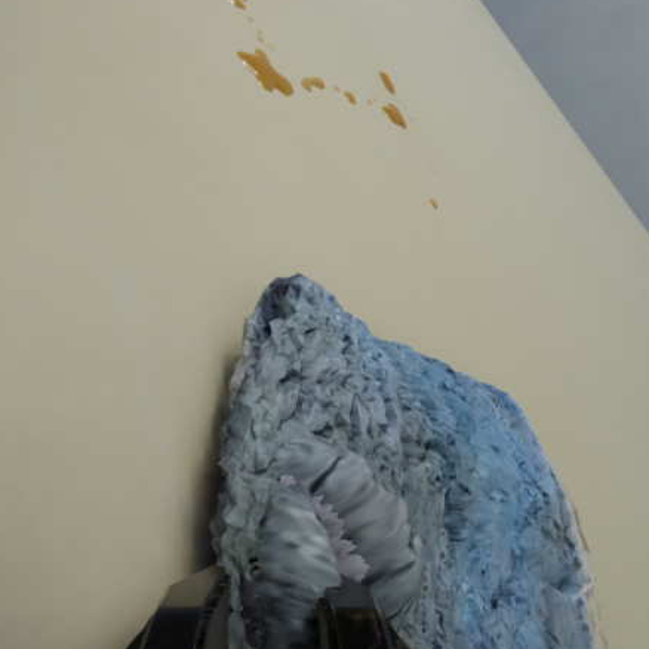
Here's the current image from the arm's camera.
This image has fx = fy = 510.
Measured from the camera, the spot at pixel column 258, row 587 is 0.082m away.
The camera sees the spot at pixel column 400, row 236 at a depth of 0.255m.
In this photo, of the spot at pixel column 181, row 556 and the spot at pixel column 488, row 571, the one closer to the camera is the spot at pixel column 181, row 556.
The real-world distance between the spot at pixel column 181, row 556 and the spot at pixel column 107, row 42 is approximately 0.163m.
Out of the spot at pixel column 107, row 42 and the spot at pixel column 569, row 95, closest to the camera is the spot at pixel column 107, row 42.
